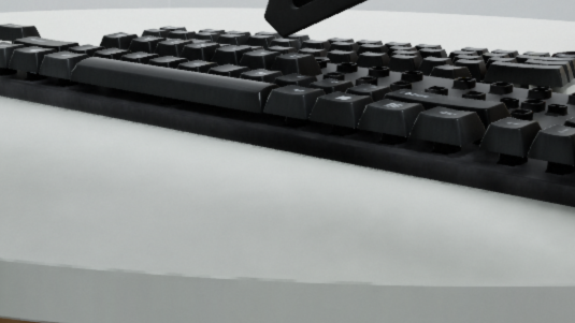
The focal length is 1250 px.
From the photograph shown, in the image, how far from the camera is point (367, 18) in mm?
1045

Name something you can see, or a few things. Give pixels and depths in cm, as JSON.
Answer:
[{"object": "black keyboard", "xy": [356, 130], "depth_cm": 49.6}]

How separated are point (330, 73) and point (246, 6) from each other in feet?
2.496

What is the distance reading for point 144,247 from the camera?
1.192 ft

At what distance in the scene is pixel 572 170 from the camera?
436 millimetres

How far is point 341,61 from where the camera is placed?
70.1 cm

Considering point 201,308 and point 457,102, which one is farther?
point 457,102

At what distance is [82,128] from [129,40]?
0.393ft

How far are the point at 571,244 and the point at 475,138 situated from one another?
0.089 meters

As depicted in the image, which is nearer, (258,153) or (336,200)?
(336,200)

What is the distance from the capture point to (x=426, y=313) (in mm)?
339

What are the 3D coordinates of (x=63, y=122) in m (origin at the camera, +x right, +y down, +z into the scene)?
(-0.099, -0.017, 0.553)

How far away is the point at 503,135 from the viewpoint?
17.41 inches

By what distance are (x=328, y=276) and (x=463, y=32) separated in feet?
2.098

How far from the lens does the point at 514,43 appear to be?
89.3 centimetres

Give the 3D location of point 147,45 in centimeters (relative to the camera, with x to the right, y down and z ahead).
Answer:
(-7.1, -5.9, 63.3)

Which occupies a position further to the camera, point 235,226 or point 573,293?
point 235,226

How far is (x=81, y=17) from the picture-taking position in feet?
3.290
